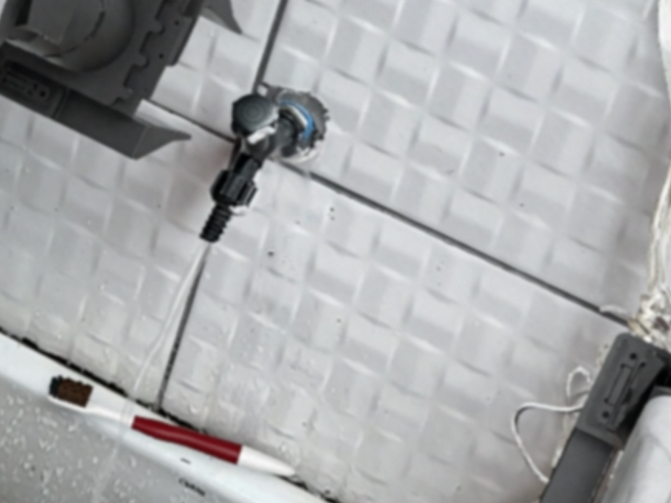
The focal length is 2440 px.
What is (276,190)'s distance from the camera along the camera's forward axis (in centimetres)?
158.0

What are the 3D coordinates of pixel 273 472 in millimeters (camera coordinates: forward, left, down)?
(1664, 42, 150)

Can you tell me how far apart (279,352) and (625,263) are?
0.838 ft

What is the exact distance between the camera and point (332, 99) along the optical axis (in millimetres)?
1536

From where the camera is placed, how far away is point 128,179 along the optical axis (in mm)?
1620

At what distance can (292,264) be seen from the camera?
62.99 inches

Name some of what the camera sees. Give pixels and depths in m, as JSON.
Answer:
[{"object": "black wall tap", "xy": [295, 122], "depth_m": 1.539}]

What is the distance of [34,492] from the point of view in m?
1.699

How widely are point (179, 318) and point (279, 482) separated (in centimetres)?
13.0

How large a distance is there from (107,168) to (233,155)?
96 millimetres

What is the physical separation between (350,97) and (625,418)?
60.9 cm

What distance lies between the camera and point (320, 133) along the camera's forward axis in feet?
5.068

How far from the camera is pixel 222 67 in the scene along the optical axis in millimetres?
1556

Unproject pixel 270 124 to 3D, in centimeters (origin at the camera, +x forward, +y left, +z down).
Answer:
(147.4, 3.9, -7.7)

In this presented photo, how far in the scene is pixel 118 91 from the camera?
132.1 centimetres
